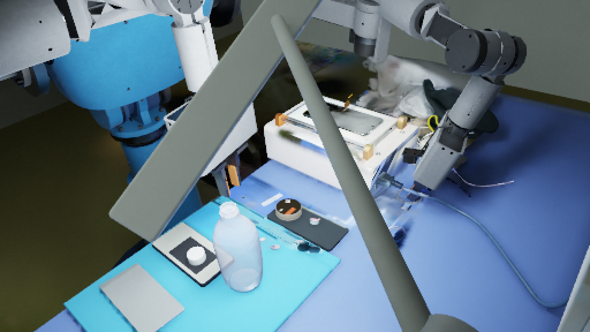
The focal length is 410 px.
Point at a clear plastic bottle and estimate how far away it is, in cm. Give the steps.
Position in the image: (237, 273)
Endpoints: (214, 251), (260, 242)
Size in the image = sqrt((260 - 214)**2 + (251 - 242)**2) = 47 px
Real size ~ 6.7 cm
Distance = focal length * real size / size in the image = 410 * 6.7 / 47 = 58.4 cm
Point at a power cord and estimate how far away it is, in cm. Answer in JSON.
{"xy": [382, 180], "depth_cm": 76.1}
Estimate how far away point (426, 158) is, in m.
0.666
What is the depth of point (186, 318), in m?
0.613
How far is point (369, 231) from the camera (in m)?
0.172
